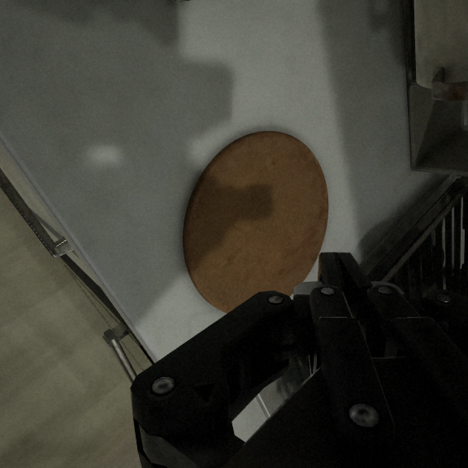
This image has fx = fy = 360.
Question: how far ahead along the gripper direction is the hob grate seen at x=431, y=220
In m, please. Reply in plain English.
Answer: The forward offset of the hob grate seen at x=431, y=220 from the gripper's fingertips along the tool axis is 0.346 m.

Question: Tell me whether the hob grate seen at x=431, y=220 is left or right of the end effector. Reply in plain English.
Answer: From the hand's current position, the hob grate seen at x=431, y=220 is to the right.

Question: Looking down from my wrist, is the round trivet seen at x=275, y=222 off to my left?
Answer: Yes

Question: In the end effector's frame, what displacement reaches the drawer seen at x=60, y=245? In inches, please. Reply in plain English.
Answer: The TCP reaches the drawer seen at x=60, y=245 after a tool-frame translation of 9.8 in to the left, 2.6 in down and 7.8 in forward.

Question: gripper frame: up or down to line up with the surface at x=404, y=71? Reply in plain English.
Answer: To aim directly at the surface at x=404, y=71, the end effector must shift, in its own frame, up.

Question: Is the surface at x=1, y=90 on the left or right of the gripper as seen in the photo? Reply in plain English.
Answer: The surface at x=1, y=90 lies to the gripper's left.

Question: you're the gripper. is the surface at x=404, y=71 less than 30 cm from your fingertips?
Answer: No

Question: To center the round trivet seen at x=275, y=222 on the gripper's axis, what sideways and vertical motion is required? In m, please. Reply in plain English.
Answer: To center the round trivet seen at x=275, y=222 on the tool axis, the gripper moves 0.022 m to the left and 0.037 m down.

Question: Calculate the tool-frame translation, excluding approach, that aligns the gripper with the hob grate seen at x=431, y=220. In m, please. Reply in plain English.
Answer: The in-plane displacement from the gripper axis to the hob grate seen at x=431, y=220 amounts to 0.213 m to the right and 0.089 m down.

